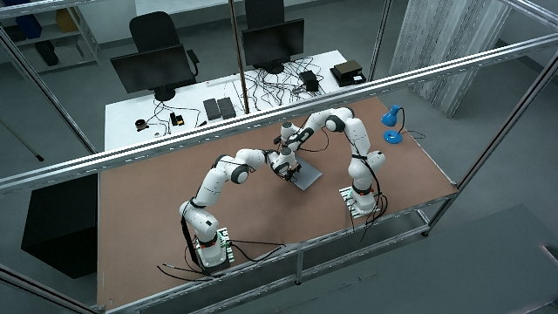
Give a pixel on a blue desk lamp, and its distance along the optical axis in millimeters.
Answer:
[388, 120], 2228 millimeters

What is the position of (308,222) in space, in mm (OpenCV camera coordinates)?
(194, 438, 2028)

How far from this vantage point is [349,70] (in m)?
2.894

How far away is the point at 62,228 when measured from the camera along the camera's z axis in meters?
2.105

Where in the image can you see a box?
(353, 65)

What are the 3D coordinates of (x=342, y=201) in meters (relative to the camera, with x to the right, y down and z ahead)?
(0.440, 0.312, 2.121)

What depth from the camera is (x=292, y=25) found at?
2818 mm

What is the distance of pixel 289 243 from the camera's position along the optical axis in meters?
1.944

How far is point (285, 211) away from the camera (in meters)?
2.088

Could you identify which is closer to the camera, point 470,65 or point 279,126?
point 470,65

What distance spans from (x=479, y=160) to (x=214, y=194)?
1.629 meters

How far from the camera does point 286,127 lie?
2.099 metres

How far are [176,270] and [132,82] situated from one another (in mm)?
1730

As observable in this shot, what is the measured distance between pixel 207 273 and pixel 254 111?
4.813 feet

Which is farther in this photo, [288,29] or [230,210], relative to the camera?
[288,29]

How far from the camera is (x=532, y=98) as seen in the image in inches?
59.19

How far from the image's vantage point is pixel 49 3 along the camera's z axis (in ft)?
5.207

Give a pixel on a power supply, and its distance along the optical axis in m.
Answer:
(212, 103), 2.760 m

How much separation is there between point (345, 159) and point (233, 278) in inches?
53.40

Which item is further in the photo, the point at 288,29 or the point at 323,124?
the point at 288,29
